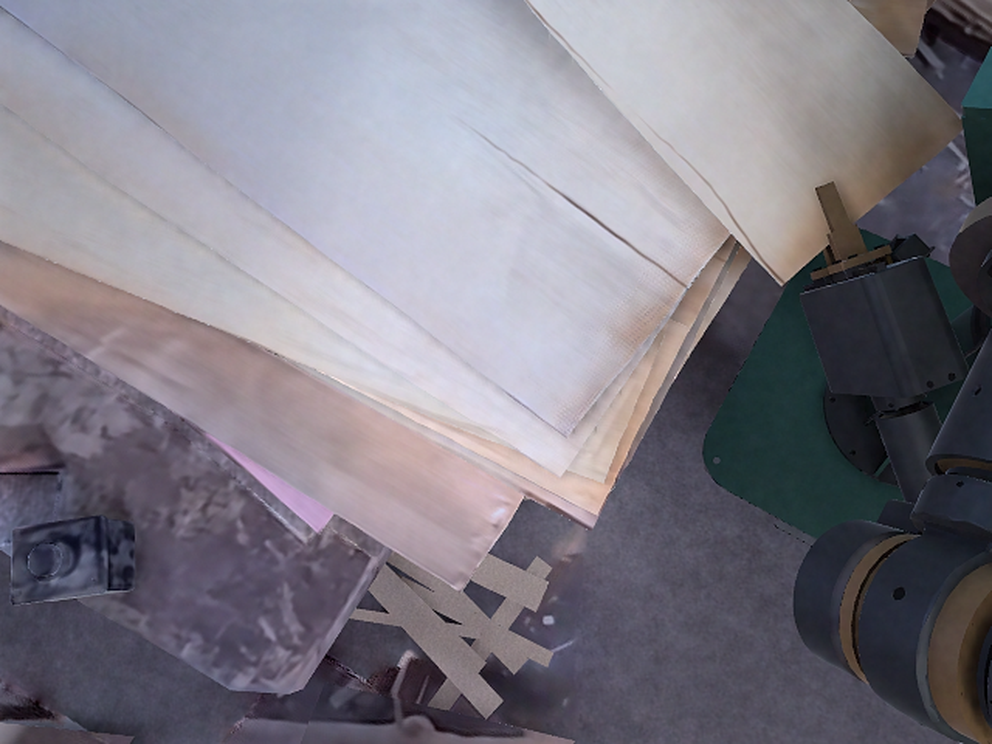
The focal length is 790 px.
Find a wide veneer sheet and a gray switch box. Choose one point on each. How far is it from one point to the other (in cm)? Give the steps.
Wide veneer sheet: at (140, 166), depth ≈ 79.2 cm
Gray switch box: at (62, 558), depth ≈ 72.7 cm
Difference in the image plane ≈ 37.8 cm
Depth difference = 79.2 - 72.7 = 6.5 cm
Distance = √(difference in the image plane² + depth difference²) = √(37.8² + 6.5²) = 38.4 cm
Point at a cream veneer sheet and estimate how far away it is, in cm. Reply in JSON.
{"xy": [750, 93], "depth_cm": 60.5}
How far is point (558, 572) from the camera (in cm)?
149.8
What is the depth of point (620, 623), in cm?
146.0
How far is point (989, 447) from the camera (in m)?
0.381
